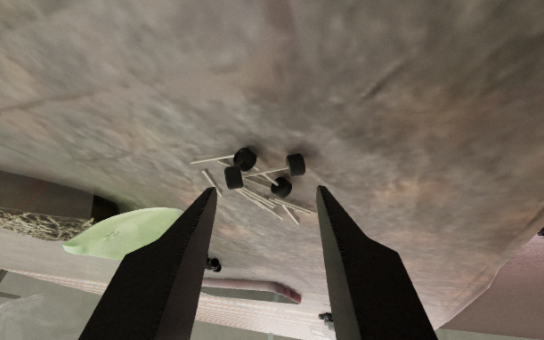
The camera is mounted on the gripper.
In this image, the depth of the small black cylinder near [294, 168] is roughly 10 centimetres.
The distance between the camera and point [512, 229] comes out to 12 centimetres.
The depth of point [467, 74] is 6 centimetres.
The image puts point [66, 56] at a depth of 8 centimetres.
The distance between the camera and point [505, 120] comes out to 7 centimetres.
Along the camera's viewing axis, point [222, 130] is 10 centimetres out.
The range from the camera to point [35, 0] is 7 centimetres.
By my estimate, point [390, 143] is 9 centimetres from the camera.
